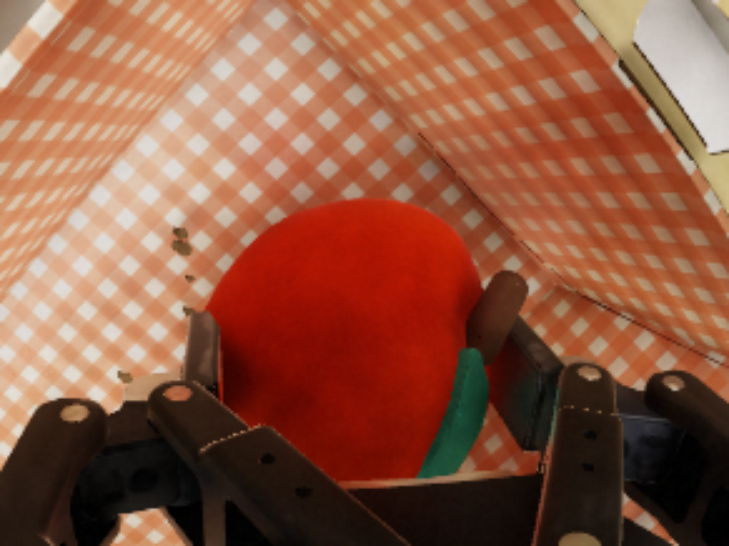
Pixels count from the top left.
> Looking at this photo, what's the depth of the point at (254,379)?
137 mm.
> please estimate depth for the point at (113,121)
153 mm.
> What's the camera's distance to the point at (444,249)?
149 mm.
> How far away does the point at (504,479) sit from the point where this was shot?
104 mm.
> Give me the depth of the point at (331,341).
131 mm.
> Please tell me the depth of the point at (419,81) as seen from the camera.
165 mm.
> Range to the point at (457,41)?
137 mm.
